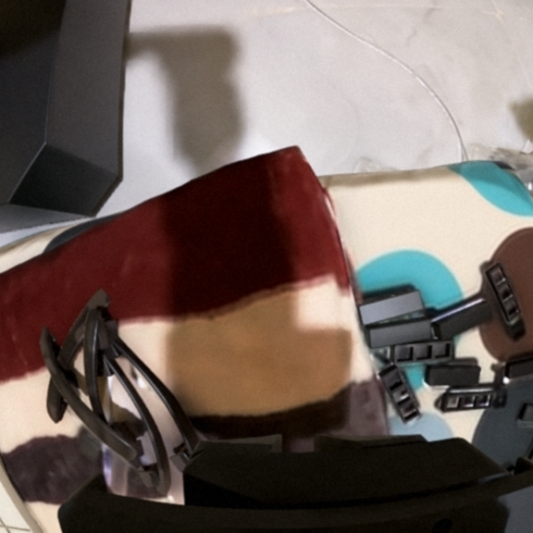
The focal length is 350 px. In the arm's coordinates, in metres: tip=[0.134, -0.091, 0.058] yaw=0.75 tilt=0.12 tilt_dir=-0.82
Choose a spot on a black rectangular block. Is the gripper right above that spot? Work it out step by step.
Black rectangular block: at (373, 316)
Where the gripper would land: (292, 398)
Gap right in the image ≈ 0.051 m
Gap up in the image ≈ 0.046 m
Image right, in the arm's axes = (cos(yaw), sin(yaw)) = (cos(0.75), sin(0.75)) = (0.732, 0.682)
Image up, in the arm's axes = (-sin(yaw), cos(yaw)) = (-0.682, 0.732)
Move = gap right × image right + gap up × image up = 0.051 × (0.732, 0.682) + 0.046 × (-0.682, 0.732) = (0.006, 0.068) m
Goal = tip + move = (0.134, -0.091) + (0.006, 0.068) = (0.140, -0.023) m
Distance to move = √(0.006² + 0.068²) = 0.068 m
Lined up (within 0.02 m)? 0.068 ≥ 0.02, so no
